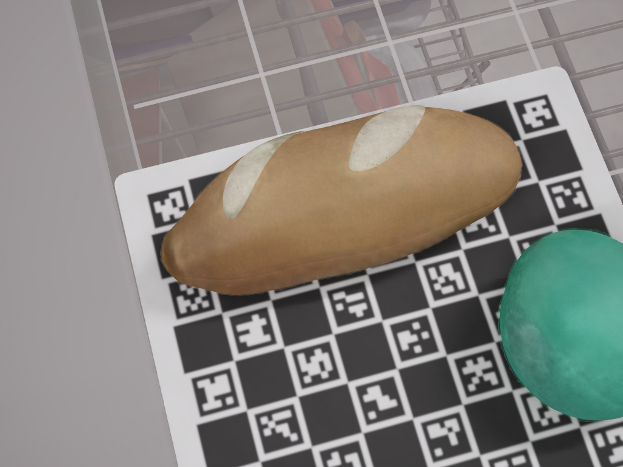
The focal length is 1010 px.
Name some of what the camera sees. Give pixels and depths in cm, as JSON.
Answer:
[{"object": "brown bread roll toy", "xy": [249, 233], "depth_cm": 35.8}]

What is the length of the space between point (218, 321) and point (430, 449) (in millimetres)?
95

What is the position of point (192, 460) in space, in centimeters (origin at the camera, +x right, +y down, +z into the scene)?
(-4.5, 8.5, 37.8)

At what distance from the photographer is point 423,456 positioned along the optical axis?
37.9 centimetres

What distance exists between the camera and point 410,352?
39.3cm

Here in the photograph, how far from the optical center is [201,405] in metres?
0.39

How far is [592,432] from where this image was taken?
0.38 m

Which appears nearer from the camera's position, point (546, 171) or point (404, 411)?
point (404, 411)

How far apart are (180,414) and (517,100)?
19.3 cm

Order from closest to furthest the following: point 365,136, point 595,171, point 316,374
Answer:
1. point 365,136
2. point 316,374
3. point 595,171

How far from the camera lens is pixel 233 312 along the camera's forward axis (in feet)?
1.31

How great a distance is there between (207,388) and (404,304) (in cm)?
8.4

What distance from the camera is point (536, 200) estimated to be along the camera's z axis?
0.42 meters

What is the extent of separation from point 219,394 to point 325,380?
4.1 centimetres

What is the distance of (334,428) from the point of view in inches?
15.07

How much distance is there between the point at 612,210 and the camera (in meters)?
0.41

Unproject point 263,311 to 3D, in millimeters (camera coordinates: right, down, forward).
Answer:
(-19, 31, 399)

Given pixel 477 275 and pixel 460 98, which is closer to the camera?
pixel 477 275
